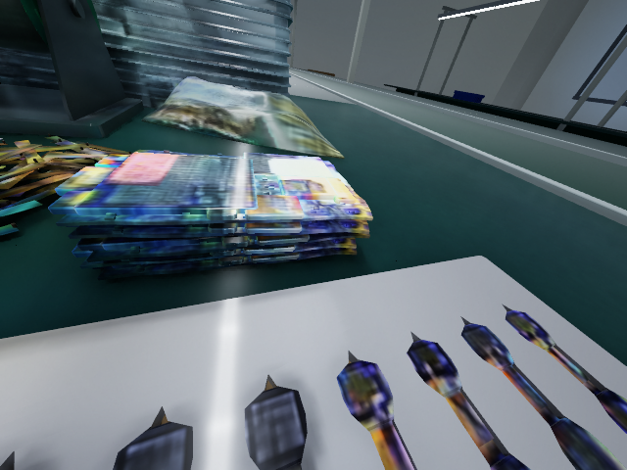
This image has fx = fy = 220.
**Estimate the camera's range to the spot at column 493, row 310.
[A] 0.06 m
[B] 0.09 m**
A

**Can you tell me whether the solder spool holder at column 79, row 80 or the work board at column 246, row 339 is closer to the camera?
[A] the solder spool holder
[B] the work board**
B

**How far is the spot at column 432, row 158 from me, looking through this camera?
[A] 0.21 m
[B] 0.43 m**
A

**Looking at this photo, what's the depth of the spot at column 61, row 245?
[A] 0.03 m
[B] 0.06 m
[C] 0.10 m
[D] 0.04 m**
B

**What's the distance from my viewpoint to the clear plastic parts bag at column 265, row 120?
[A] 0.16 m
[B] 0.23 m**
A

